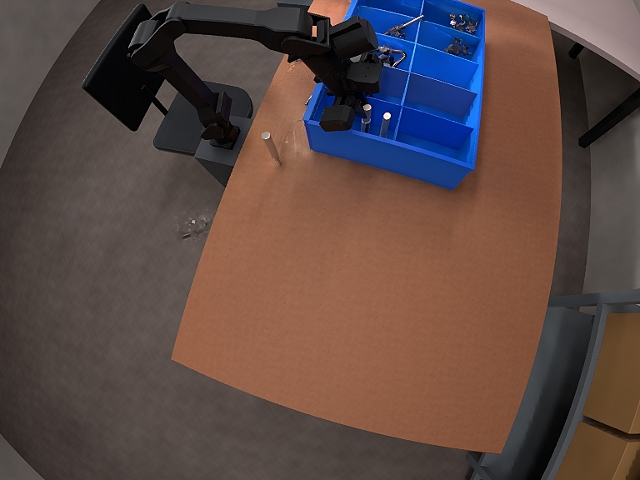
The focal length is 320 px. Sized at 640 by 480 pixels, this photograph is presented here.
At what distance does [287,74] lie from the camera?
817 mm

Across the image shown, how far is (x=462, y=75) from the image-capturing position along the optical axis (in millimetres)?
725

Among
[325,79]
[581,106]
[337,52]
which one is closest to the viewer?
[337,52]

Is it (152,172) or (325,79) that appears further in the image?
(152,172)

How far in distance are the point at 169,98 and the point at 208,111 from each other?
141.2 cm

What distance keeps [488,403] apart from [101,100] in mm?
1404

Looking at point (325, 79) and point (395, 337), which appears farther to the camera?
point (395, 337)

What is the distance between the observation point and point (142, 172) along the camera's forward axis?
1.624 meters

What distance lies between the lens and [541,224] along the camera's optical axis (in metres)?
0.686

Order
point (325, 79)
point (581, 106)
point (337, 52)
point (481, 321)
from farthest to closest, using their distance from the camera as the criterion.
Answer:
point (581, 106)
point (481, 321)
point (325, 79)
point (337, 52)

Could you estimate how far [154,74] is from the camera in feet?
3.344

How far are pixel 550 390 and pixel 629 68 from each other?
4.737 ft

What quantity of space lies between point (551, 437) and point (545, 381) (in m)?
0.306

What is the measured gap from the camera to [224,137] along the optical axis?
0.741m

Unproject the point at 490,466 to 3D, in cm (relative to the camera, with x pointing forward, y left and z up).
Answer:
(105.3, -75.4, -100.1)

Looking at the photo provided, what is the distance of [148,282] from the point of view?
1.499 metres

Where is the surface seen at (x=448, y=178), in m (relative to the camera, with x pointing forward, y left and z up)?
(0.670, -0.284, 0.135)

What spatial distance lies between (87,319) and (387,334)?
170.2 centimetres

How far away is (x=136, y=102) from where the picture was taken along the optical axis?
0.986 m

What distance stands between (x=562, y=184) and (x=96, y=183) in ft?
8.928

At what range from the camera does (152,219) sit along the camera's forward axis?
61.52 inches

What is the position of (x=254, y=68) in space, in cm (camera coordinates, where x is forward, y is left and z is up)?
(169.4, 38.3, 100.2)

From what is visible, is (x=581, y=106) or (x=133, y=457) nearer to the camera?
(x=133, y=457)
